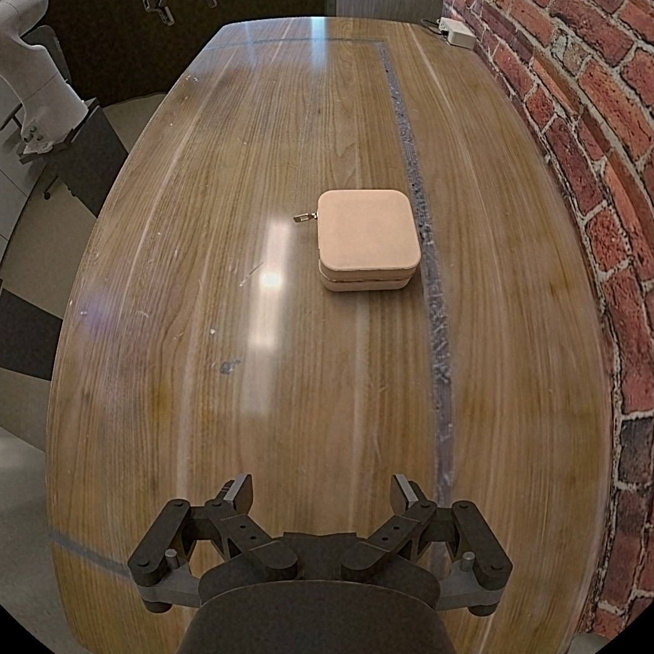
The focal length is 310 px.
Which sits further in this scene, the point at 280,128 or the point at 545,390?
the point at 280,128

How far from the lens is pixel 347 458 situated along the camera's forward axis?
10.85 inches

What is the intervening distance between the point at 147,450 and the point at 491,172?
58.0 centimetres

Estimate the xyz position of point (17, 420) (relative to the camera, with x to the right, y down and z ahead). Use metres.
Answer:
(-1.723, 0.588, 1.050)

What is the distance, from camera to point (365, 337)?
12.15 inches

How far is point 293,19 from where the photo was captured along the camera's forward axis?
1.850 feet

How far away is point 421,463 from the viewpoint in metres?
0.273

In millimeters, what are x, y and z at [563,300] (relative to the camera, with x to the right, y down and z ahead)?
(309, -27, 319)

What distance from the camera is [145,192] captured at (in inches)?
14.46

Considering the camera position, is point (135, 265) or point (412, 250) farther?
point (135, 265)

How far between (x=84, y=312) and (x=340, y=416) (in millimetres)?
345

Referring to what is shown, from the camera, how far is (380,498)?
0.264 metres

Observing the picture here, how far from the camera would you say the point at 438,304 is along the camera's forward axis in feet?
1.043

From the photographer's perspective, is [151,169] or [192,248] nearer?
[192,248]

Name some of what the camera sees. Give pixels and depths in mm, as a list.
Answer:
- white power strip (462, 32): 477 mm
- pink jewelry box (357, 232): 283 mm

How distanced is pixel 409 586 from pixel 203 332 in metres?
0.294

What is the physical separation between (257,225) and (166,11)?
1.488 feet

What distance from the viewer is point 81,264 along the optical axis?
1.101 feet
